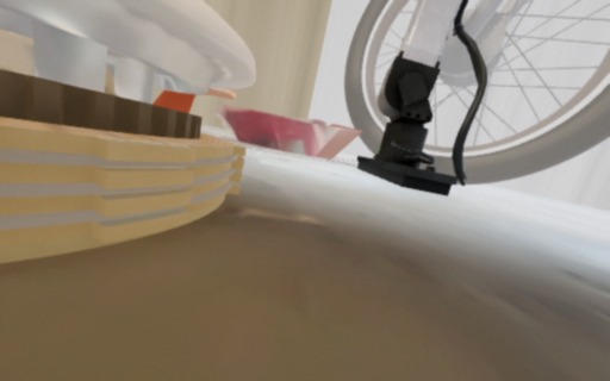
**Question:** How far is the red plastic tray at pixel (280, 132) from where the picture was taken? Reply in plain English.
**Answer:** The red plastic tray at pixel (280, 132) lies at roughly 47.5 centimetres from the camera.

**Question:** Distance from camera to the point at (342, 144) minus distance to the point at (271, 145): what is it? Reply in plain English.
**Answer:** Measured from the camera, the point at (342, 144) sits behind the point at (271, 145) by 8.9 centimetres.

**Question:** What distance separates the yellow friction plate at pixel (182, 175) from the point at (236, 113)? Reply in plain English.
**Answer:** The distance of the yellow friction plate at pixel (182, 175) from the point at (236, 113) is about 45.8 centimetres.

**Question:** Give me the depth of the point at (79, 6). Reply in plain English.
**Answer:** The scene depth at the point at (79, 6) is 3.9 centimetres.

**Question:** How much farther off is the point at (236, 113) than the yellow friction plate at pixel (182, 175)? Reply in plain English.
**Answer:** The point at (236, 113) sits deeper in the scene than the yellow friction plate at pixel (182, 175), by 41.8 centimetres.

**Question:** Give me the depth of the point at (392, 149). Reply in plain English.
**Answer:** Relative to the camera, the point at (392, 149) sits at a depth of 34.2 centimetres.

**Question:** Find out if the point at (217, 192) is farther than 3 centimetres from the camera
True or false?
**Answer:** true

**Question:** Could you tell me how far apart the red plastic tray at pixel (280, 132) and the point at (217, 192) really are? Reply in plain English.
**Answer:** The distance from the red plastic tray at pixel (280, 132) to the point at (217, 192) is 42.7 centimetres.

